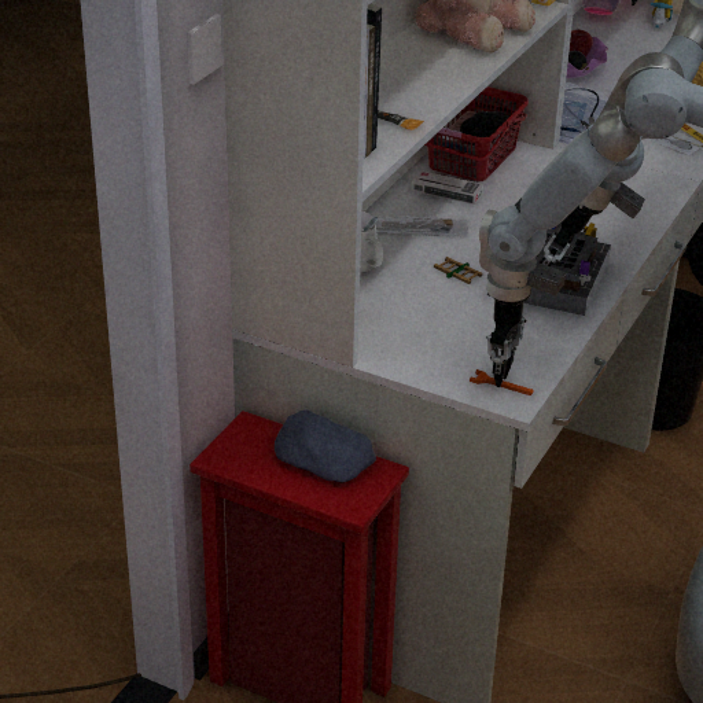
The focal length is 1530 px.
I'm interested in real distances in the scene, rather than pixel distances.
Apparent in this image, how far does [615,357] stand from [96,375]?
133.9 cm

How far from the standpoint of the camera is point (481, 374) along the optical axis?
2.713 m

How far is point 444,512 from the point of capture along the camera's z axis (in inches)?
110.68

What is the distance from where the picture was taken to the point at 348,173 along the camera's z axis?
2.523 metres

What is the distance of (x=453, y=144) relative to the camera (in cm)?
328.3

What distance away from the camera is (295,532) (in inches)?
109.51

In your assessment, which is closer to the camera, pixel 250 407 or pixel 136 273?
pixel 136 273

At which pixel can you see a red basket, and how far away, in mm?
(482,169), 3297 mm

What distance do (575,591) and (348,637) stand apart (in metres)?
0.718

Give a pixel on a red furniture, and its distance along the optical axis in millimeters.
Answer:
[271,549], 2839 millimeters

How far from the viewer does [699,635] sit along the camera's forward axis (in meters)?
2.925

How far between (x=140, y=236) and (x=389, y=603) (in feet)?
2.981

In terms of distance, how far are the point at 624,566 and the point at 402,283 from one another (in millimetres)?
918

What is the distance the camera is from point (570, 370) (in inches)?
108.78

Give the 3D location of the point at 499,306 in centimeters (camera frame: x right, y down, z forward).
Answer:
(24.9, -7.5, 258.2)

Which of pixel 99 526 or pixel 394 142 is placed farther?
pixel 99 526

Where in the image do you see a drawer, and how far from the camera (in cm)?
(538, 433), 269.4 cm

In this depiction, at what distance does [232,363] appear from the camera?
287.0cm

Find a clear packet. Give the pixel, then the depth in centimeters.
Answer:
[397, 225], 313.0 centimeters

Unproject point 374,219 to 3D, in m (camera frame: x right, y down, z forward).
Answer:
(0.043, -0.253, 2.923)

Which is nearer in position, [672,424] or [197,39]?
[197,39]
